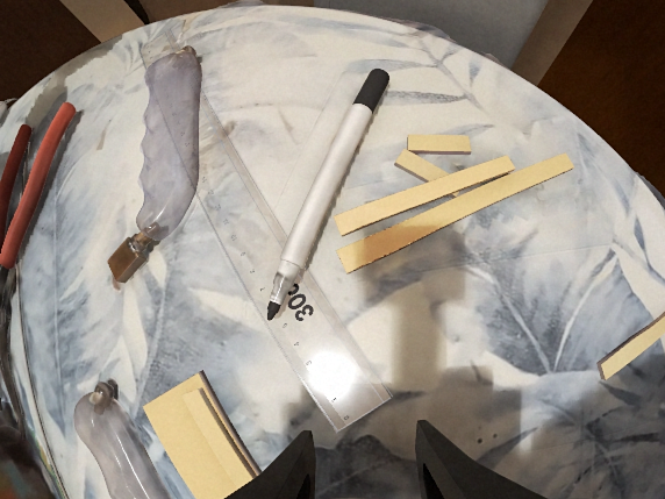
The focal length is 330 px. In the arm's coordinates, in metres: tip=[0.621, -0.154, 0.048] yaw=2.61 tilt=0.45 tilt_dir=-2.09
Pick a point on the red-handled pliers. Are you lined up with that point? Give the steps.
Red-handled pliers: pixel (13, 246)
Spot straight below the gripper: (364, 413)
Gap right in the image ≈ -0.252 m
Gap up in the image ≈ 0.091 m
Image right, in the arm's axes = (cos(yaw), sin(yaw)) = (cos(2.61), sin(2.61)) = (-0.862, 0.507)
Image up, in the arm's axes = (-sin(yaw), cos(yaw)) = (-0.507, -0.862)
Move = gap right × image right + gap up × image up = -0.252 × (-0.862, 0.507) + 0.091 × (-0.507, -0.862) = (0.171, -0.206) m
New position = tip + move = (0.621, -0.154) + (0.171, -0.206) = (0.792, -0.360) m
Distance to move = √(0.171² + (-0.206)²) = 0.268 m
Lined up (within 0.02 m)? 0.268 ≥ 0.02, so no
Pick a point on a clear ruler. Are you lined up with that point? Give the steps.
Clear ruler: pixel (222, 202)
Spot straight below the gripper: (364, 413)
Gap right in the image ≈ -0.069 m
Gap up in the image ≈ 0.102 m
Image right, in the arm's axes = (cos(yaw), sin(yaw)) = (cos(2.61), sin(2.61)) = (-0.862, 0.507)
Image up, in the arm's axes = (-sin(yaw), cos(yaw)) = (-0.507, -0.862)
Move = gap right × image right + gap up × image up = -0.069 × (-0.862, 0.507) + 0.102 × (-0.507, -0.862) = (0.008, -0.123) m
New position = tip + move = (0.621, -0.154) + (0.008, -0.123) = (0.629, -0.277) m
Distance to move = √(0.008² + (-0.123)²) = 0.123 m
Lined up (within 0.02 m)? 0.123 ≥ 0.02, so no
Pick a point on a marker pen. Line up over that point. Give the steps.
Marker pen: pixel (291, 250)
Spot straight below the gripper: (364, 413)
Gap right in the image ≈ -0.030 m
Gap up in the image ≈ 0.072 m
Image right, in the arm's axes = (cos(yaw), sin(yaw)) = (cos(2.61), sin(2.61)) = (-0.862, 0.507)
Image up, in the arm's axes = (-sin(yaw), cos(yaw)) = (-0.507, -0.862)
Move = gap right × image right + gap up × image up = -0.030 × (-0.862, 0.507) + 0.072 × (-0.507, -0.862) = (-0.011, -0.077) m
New position = tip + move = (0.621, -0.154) + (-0.011, -0.077) = (0.610, -0.231) m
Distance to move = √((-0.011)² + (-0.077)²) = 0.078 m
Lined up before moving (within 0.02 m)? 0.078 ≥ 0.02, so no
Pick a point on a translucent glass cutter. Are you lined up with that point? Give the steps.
Translucent glass cutter: pixel (177, 150)
Spot straight below the gripper: (364, 413)
Gap right in the image ≈ -0.093 m
Gap up in the image ≈ 0.128 m
Image right, in the arm's axes = (cos(yaw), sin(yaw)) = (cos(2.61), sin(2.61)) = (-0.862, 0.507)
Image up, in the arm's axes = (-sin(yaw), cos(yaw)) = (-0.507, -0.862)
Move = gap right × image right + gap up × image up = -0.093 × (-0.862, 0.507) + 0.128 × (-0.507, -0.862) = (0.015, -0.157) m
New position = tip + move = (0.621, -0.154) + (0.015, -0.157) = (0.636, -0.311) m
Distance to move = √(0.015² + (-0.157)²) = 0.158 m
Lined up (within 0.02 m)? 0.158 ≥ 0.02, so no
